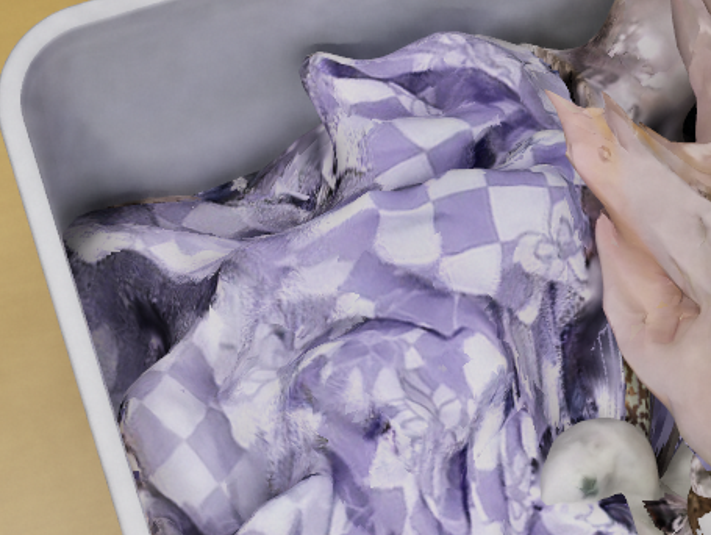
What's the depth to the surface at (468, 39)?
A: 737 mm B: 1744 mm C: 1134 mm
C
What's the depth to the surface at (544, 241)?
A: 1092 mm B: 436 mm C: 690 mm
A
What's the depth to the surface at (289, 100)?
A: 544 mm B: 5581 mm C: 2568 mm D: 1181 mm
D
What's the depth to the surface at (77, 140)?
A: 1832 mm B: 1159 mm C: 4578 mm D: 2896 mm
B
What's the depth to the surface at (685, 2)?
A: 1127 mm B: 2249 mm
A
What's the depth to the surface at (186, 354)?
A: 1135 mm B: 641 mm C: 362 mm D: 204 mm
A
